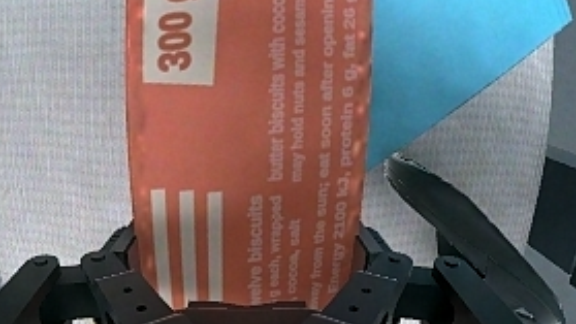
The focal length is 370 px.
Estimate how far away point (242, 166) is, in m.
0.124
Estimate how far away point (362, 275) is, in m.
0.093
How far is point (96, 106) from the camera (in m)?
0.291
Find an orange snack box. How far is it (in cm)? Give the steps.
Location: (213, 65)
Endpoints: (126, 117), (369, 123)
Apparent size = √((369 - 126)² + (123 - 117)²) = 243 px
Physical size ≈ 8.2 cm
Depth = focal length × physical size / apparent size = 370 × 8.2 / 243 = 12.5 cm
